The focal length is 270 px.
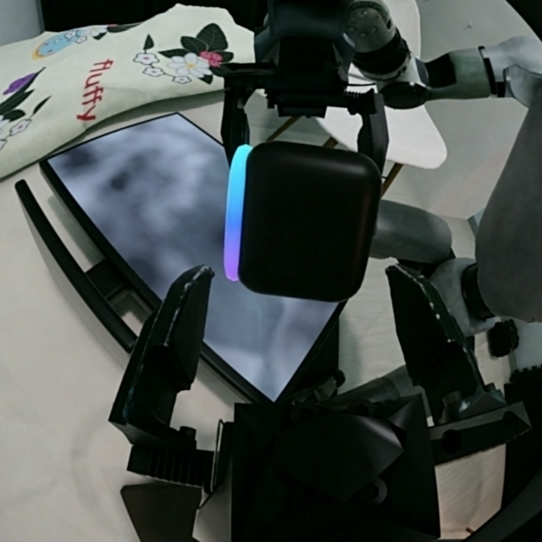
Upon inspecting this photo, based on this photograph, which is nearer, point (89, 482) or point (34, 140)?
point (89, 482)

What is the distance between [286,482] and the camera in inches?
1.33

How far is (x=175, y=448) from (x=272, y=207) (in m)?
0.100

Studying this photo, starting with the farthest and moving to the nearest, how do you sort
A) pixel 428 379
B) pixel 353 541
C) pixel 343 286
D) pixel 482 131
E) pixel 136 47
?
1. pixel 482 131
2. pixel 136 47
3. pixel 343 286
4. pixel 428 379
5. pixel 353 541

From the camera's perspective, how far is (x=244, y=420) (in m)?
0.042

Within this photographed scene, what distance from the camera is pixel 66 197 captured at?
0.232 m

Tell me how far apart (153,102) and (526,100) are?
1.944 ft

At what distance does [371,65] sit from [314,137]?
3.441ft

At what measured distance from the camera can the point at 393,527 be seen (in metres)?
0.025

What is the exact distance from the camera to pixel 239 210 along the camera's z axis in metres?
0.123

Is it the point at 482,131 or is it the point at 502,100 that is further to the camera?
the point at 482,131

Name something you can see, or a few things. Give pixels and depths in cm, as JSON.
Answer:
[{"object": "small speaker", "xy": [278, 217], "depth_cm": 11.9}]

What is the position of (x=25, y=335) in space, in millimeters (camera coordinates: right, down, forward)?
(-303, 79, 234)

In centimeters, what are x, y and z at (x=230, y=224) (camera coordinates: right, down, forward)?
(-1.9, -2.2, 12.5)

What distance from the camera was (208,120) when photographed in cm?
43.0

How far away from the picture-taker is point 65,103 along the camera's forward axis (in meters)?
0.292

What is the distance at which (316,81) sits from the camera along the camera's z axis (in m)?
0.139

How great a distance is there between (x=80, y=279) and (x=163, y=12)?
134.5cm
